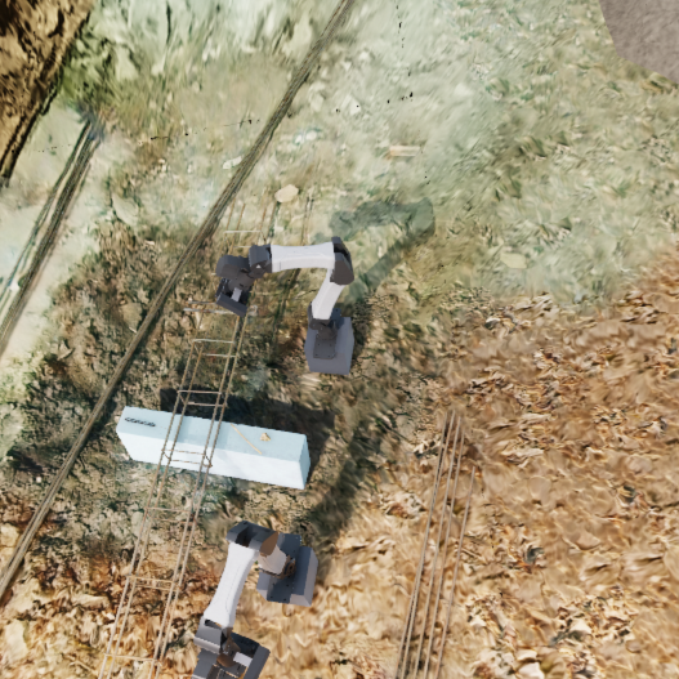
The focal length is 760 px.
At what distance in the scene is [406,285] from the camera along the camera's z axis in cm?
280.4

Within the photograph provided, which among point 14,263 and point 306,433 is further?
point 14,263

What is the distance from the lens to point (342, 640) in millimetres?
2207

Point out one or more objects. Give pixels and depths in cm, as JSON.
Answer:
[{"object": "light blue rectangular block", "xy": [290, 459], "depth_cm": 228.9}]

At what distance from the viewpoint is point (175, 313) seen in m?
2.82

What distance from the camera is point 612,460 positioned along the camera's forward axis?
2384 millimetres

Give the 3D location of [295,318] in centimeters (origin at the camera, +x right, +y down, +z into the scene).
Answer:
(-15.9, -7.4, 274.7)

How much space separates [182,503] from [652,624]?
4.805 feet

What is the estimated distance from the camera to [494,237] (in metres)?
2.89

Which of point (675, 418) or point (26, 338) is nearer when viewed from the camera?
point (675, 418)

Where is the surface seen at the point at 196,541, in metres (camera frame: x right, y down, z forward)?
(-0.453, 0.641, 2.367)

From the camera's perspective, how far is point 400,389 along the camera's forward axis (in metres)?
2.60

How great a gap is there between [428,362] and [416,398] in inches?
5.86

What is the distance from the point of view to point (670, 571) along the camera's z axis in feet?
7.22

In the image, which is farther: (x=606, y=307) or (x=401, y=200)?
(x=401, y=200)

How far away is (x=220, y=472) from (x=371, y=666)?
30.24 inches

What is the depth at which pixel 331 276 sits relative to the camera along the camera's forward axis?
225.3 cm

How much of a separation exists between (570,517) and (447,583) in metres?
0.43
